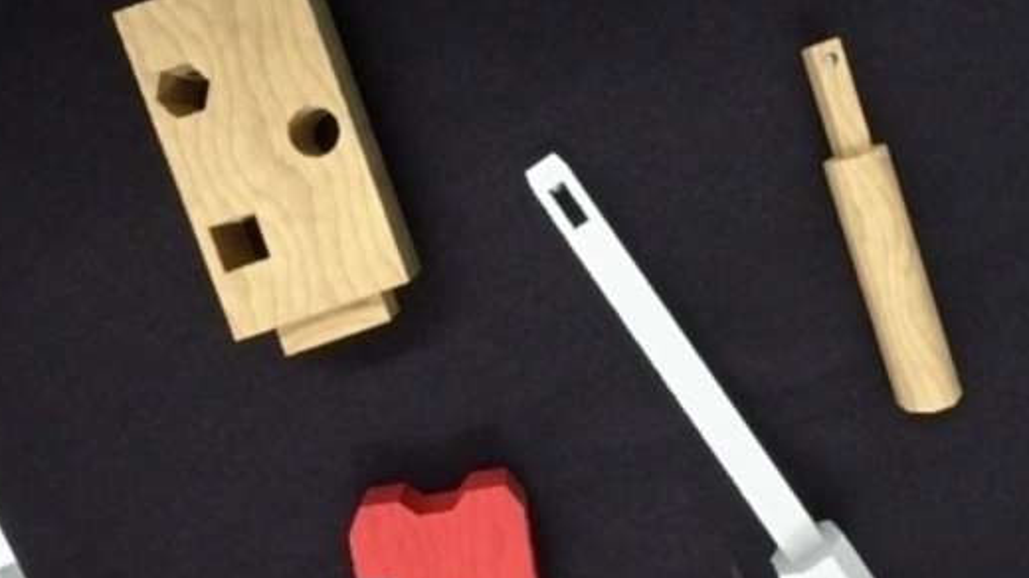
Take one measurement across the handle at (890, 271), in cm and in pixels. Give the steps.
Physical size ≈ 12.9 cm
Edge pixels: (820, 43), (933, 411)
Size in the image = √((933 - 820)² + (411 - 43)²) = 385 px
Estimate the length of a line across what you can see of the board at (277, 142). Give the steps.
Physical size ≈ 6.2 cm
Edge pixels: (176, 179), (365, 111)
Size in the image = √((365 - 176)² + (179 - 111)²) = 201 px
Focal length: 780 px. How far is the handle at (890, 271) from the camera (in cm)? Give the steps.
Depth = focal length · physical size / size in the image = 780 · 12.9 / 385 = 26.1 cm
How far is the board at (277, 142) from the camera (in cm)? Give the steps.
Depth = focal length · physical size / size in the image = 780 · 6.2 / 201 = 24.1 cm
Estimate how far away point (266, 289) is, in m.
0.247
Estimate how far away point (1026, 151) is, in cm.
27.7
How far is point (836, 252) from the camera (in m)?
0.279
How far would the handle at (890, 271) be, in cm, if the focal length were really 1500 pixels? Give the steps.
Depth = focal length · physical size / size in the image = 1500 · 12.9 / 385 = 50.3 cm
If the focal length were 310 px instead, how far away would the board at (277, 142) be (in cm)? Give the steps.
Depth = focal length · physical size / size in the image = 310 · 6.2 / 201 = 9.6 cm
